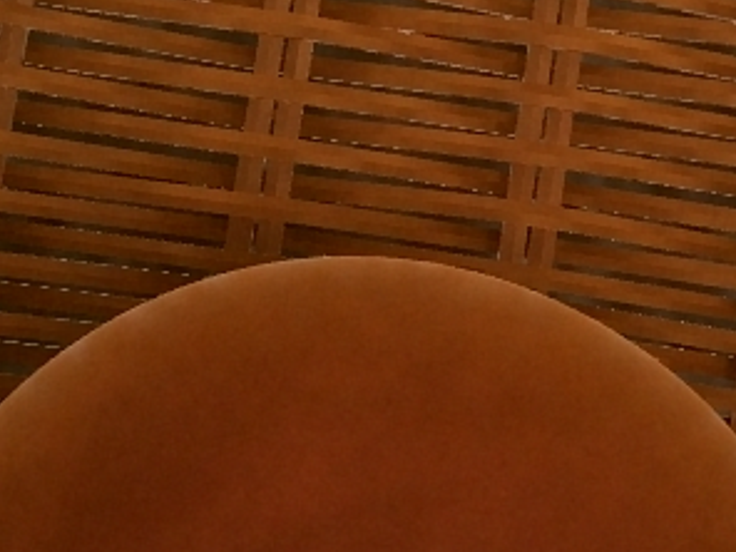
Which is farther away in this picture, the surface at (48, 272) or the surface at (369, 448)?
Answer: The surface at (48, 272)
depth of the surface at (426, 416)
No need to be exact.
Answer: About 9 cm
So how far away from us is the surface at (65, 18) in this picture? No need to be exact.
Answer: About 14 cm
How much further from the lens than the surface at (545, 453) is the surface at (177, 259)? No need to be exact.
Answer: About 5 cm
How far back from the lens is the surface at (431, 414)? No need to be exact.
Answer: About 9 cm
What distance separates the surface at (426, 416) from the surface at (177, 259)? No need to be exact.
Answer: About 5 cm
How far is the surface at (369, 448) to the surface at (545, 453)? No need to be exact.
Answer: About 1 cm
